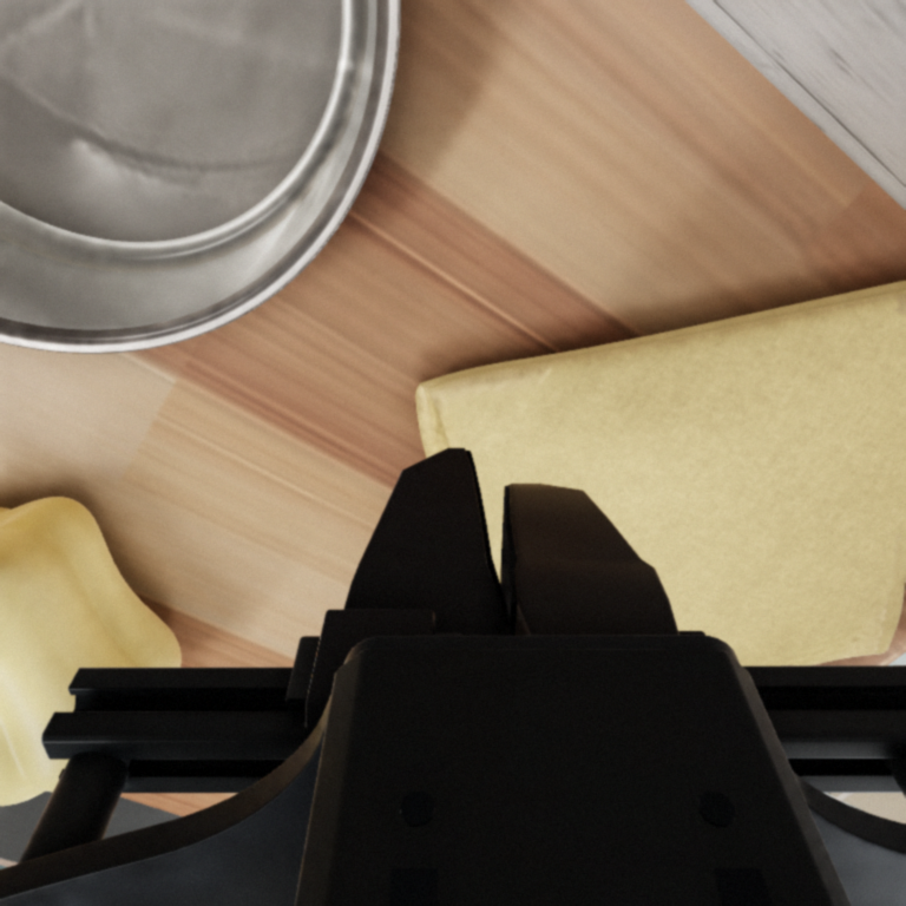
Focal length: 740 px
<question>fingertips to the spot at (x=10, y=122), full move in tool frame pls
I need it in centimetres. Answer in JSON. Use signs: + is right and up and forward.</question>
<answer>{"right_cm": -8.1, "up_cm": 5.5, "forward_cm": 3.7}</answer>
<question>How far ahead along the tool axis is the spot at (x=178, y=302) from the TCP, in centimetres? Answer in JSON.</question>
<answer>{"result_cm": 1.8}</answer>
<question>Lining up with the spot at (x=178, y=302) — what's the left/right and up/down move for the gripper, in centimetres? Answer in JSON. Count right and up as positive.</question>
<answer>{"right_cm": -5.1, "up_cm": 3.0}</answer>
